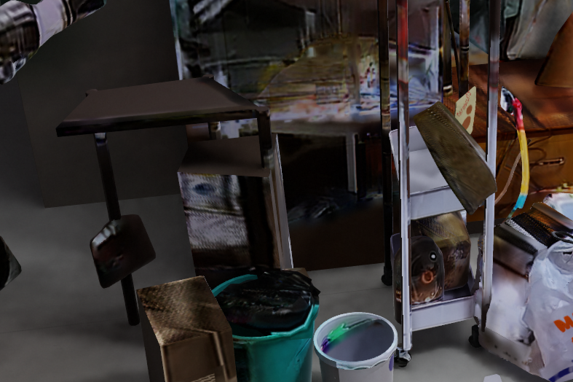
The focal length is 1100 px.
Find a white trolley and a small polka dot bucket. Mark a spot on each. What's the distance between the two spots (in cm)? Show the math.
White trolley: pixel (435, 218), depth ≈ 262.5 cm
Small polka dot bucket: pixel (370, 346), depth ≈ 243.9 cm
Offset in the image plane ≈ 32.8 cm
Depth offset = 262.5 - 243.9 = 18.6 cm
Total distance = sqrt(offset in the image plane^2 + depth offset^2) = sqrt(32.8^2 + 18.6^2) = 37.7 cm
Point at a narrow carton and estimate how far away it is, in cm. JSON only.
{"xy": [198, 367], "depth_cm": 221.6}
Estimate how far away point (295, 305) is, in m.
2.292
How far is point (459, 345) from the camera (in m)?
2.597
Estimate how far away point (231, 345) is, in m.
2.221
